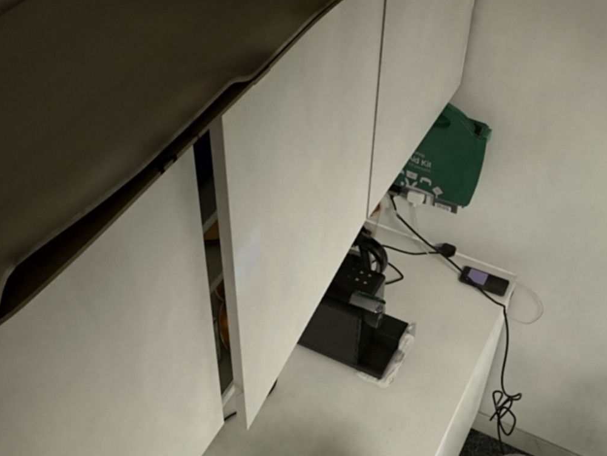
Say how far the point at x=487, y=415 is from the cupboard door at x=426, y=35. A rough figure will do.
1.8 m.
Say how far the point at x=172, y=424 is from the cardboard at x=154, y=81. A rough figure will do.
0.6 m.
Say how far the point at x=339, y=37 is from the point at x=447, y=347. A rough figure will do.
1.3 m.
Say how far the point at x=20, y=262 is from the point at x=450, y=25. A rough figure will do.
1.5 m.
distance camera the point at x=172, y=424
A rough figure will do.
1.2 m.
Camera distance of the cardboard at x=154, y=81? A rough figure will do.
0.9 m.
